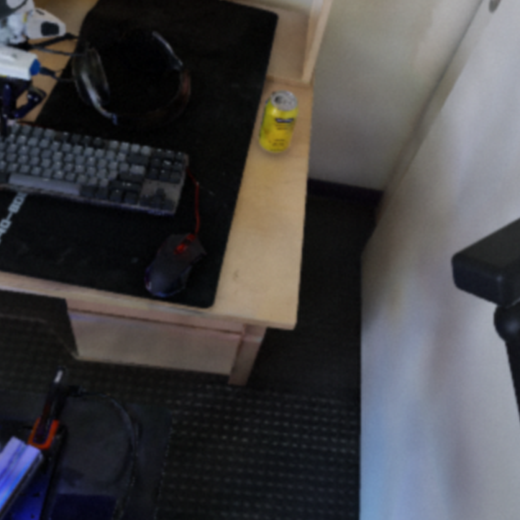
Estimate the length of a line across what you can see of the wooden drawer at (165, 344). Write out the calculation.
True size ≈ 39.6 cm
Edge pixels: (72, 331), (235, 354)
Size in pixels = sqrt((235 - 72)^2 + (354 - 331)^2) = 165 px
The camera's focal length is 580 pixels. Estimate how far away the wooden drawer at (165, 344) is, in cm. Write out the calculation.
Distance from the camera = focal length * true size / size in pixels = 580 * 39.6 / 165 = 139.2 cm
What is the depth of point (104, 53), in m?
1.247
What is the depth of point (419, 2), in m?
1.470
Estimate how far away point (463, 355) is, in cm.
107.5
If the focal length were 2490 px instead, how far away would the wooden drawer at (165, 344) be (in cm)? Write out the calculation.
Distance from the camera = focal length * true size / size in pixels = 2490 * 39.6 / 165 = 597.6 cm
